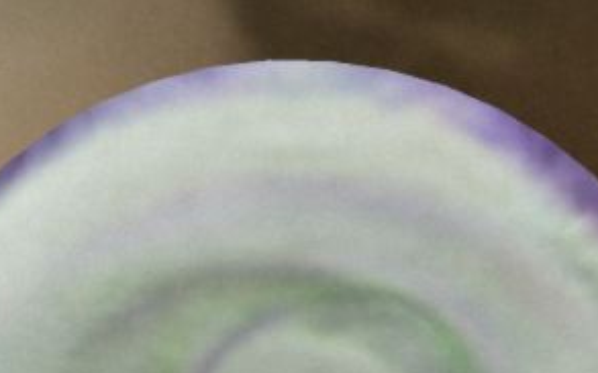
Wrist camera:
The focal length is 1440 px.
Along the camera's viewing axis, pixel (276,306) is 0.143 metres out.
Along the camera's viewing axis, pixel (15,339) is 0.142 metres out.
From where the picture was taken, pixel (56,1) is about 0.230 metres away.
Seen from the camera, pixel (488,263) lies at a depth of 0.139 metres.
